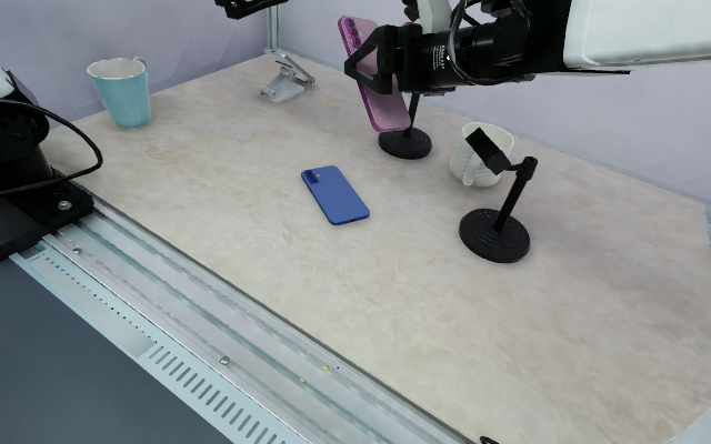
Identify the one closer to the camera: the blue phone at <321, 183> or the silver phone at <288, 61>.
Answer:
blue phone
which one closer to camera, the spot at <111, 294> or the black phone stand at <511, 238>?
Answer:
spot at <111, 294>
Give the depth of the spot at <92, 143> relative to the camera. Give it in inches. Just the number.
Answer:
19.4
